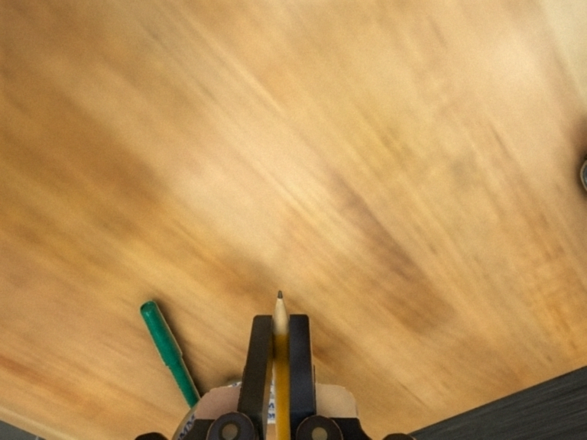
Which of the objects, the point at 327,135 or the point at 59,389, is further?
the point at 59,389

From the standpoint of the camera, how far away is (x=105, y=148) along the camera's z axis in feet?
0.427

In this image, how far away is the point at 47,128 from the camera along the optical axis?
126 millimetres

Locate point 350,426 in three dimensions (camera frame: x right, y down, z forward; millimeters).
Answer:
(15, 56, 95)

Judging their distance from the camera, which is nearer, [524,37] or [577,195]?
[524,37]

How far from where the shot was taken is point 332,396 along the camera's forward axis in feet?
0.334

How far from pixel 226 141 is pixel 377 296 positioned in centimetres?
10.1

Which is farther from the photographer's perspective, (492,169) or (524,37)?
(492,169)

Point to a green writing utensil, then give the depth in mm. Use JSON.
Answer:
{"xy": [186, 390], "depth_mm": 197}

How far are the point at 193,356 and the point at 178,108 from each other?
0.449 ft

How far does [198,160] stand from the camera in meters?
0.132

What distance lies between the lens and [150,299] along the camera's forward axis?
0.562 ft

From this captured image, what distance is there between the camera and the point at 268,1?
0.344 ft

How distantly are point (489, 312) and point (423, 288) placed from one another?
0.127 feet

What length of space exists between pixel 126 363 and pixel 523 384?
230mm

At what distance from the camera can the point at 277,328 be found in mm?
123

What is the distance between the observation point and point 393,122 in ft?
0.406

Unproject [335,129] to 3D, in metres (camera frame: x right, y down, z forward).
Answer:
(0.015, -0.033, 0.125)
